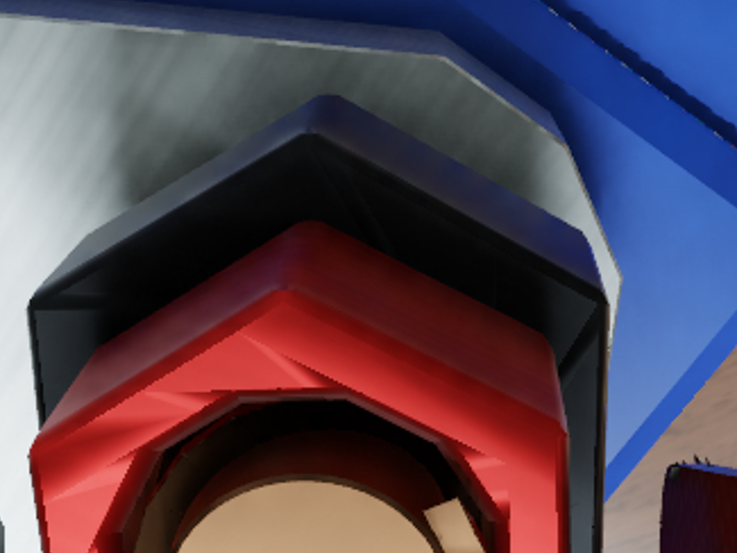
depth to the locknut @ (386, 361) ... 0.079 metres.
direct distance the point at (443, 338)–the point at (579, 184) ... 0.041 metres.
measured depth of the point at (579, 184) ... 0.121 metres.
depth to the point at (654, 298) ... 0.139 metres.
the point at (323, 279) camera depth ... 0.083 metres.
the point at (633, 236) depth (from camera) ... 0.137 metres.
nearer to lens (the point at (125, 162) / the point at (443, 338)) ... The point at (443, 338).
